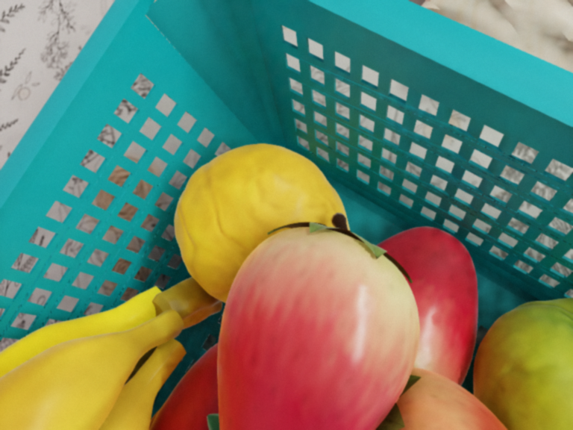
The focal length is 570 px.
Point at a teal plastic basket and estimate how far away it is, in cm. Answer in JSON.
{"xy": [404, 43], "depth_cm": 16.0}
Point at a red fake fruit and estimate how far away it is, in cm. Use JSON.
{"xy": [358, 327], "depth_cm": 14.1}
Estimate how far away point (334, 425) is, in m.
0.142
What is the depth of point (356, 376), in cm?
14.1
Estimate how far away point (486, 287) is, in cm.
24.0
